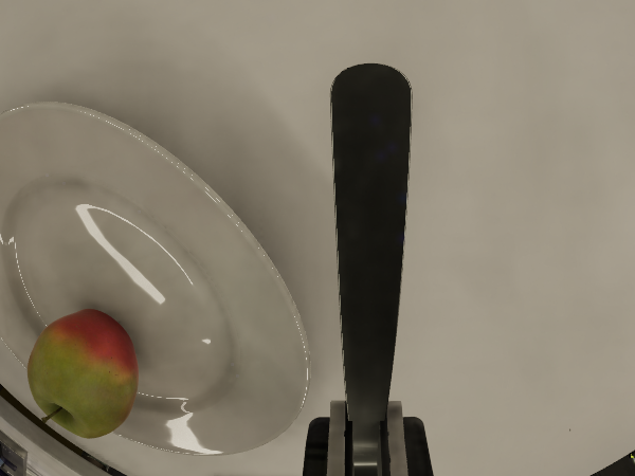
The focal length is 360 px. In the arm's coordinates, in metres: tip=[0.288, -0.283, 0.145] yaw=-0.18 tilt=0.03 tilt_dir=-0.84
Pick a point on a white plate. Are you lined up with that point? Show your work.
White plate: pixel (101, 213)
Where the gripper would land: (359, 285)
Gap right in the image ≈ -0.129 m
Gap up in the image ≈ 0.047 m
Image right, in the arm's axes = (cos(yaw), sin(yaw)) = (cos(-0.18), sin(-0.18)) = (0.984, -0.179)
Image up, in the arm's axes = (-sin(yaw), cos(yaw)) = (0.179, 0.984)
Move = gap right · image right + gap up · image up = -0.129 · (0.984, -0.179) + 0.047 · (0.179, 0.984) = (-0.119, 0.069) m
Goal = tip + move = (0.288, -0.283) + (-0.119, 0.069) = (0.169, -0.214) m
Distance to move = √((-0.119)² + 0.069²) = 0.138 m
Lined up (within 0.02 m)? 0.138 ≥ 0.02, so no
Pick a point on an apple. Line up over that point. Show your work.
Apple: pixel (80, 390)
Where the gripper would land: (359, 285)
Gap right in the image ≈ -0.136 m
Gap up in the image ≈ -0.021 m
Image right, in the arm's axes = (cos(yaw), sin(yaw)) = (cos(-0.18), sin(-0.18)) = (0.984, -0.179)
Image up, in the arm's axes = (-sin(yaw), cos(yaw)) = (0.179, 0.984)
Move = gap right · image right + gap up · image up = -0.136 · (0.984, -0.179) + (-0.021) · (0.179, 0.984) = (-0.138, 0.004) m
Goal = tip + move = (0.288, -0.283) + (-0.138, 0.004) = (0.150, -0.279) m
Distance to move = √((-0.138)² + 0.004²) = 0.138 m
Already lined up (within 0.02 m)? 0.138 ≥ 0.02, so no
